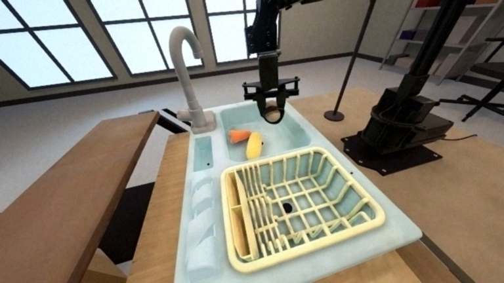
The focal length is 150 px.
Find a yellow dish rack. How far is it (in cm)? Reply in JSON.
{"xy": [229, 192], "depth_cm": 20.5}
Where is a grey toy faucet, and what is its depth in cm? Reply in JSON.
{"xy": [178, 35], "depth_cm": 23.6}
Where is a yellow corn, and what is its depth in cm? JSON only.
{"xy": [255, 137], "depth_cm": 33.7}
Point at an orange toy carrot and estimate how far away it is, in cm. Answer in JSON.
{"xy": [237, 137], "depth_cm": 36.1}
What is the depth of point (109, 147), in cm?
31.3
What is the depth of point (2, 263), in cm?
16.5
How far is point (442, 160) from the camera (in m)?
0.405
